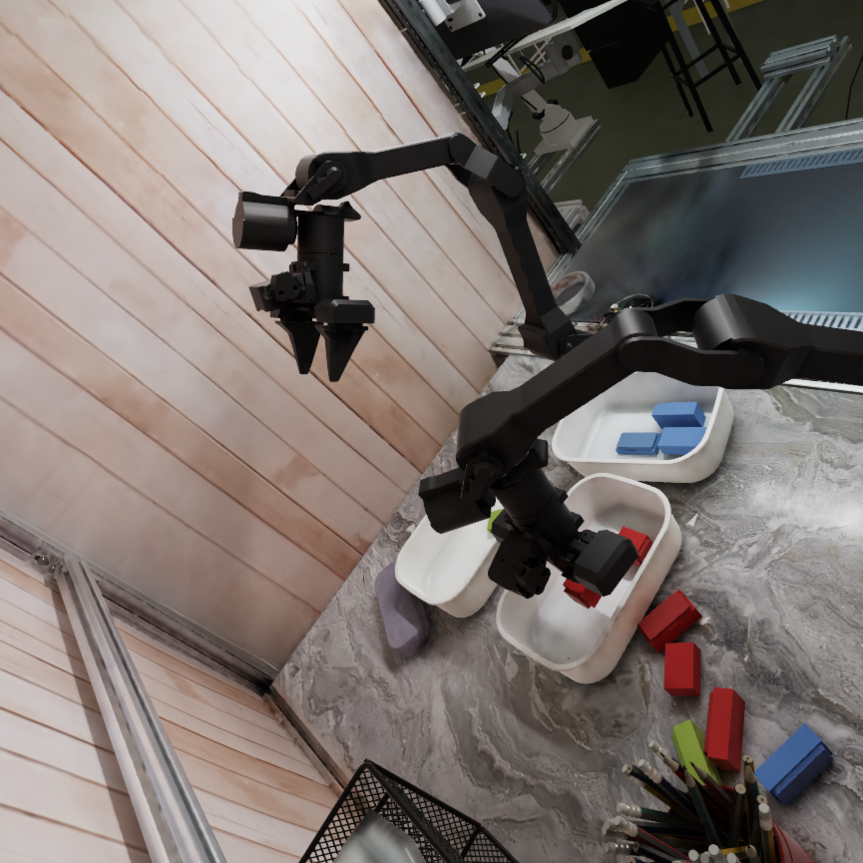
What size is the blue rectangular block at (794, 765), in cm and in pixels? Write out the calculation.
Physical span: about 6.3 cm
Edges: (768, 791), (821, 739)
Span in the image = sqrt((821 - 768)^2 + (791 - 739)^2) = 74 px
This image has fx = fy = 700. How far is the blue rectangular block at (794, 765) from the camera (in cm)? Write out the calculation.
Distance = focal length * physical span / span in the image = 700 * 6.3 / 74 = 59.6 cm
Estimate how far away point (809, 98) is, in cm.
136.7
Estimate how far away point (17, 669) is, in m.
0.666
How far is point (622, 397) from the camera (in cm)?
106.8
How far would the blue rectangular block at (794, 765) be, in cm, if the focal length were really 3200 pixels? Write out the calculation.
Distance = focal length * physical span / span in the image = 3200 * 6.3 / 74 = 272.4 cm
